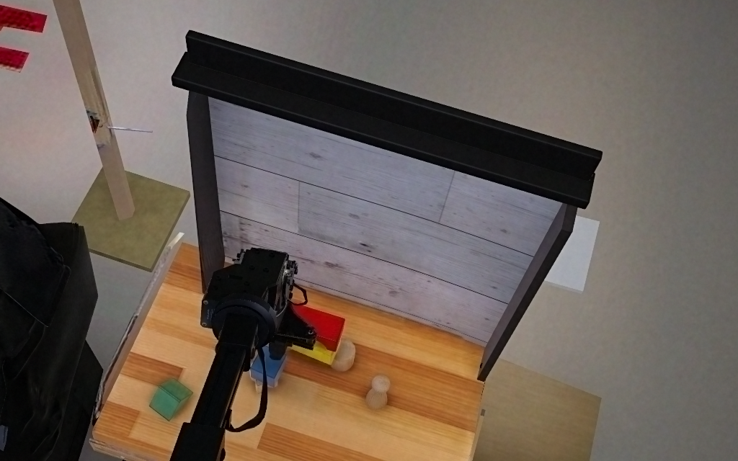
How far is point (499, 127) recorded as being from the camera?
690 millimetres

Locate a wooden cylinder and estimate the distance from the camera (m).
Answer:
[341, 354], 0.978 m

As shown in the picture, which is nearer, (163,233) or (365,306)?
(365,306)

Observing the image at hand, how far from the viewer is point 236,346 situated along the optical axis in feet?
2.11

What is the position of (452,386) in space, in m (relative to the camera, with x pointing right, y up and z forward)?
(0.095, -0.178, 1.002)

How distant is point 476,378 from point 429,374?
55 mm

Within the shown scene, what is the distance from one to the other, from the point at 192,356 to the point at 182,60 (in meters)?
0.39

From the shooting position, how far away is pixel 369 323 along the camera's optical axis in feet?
3.38

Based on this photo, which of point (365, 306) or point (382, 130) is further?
point (365, 306)

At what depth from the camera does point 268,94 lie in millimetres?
728

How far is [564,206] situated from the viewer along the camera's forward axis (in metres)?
0.72

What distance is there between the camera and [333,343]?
92.9 cm

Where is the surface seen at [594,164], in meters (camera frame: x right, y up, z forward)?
(0.177, 0.052, 0.691)

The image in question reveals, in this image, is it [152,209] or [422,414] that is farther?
[152,209]

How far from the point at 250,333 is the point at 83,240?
2.248 ft

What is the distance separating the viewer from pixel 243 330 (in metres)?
0.66

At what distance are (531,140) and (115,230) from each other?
1132 millimetres

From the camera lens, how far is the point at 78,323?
1252 millimetres

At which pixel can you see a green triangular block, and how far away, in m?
(165, 405), 0.952 m
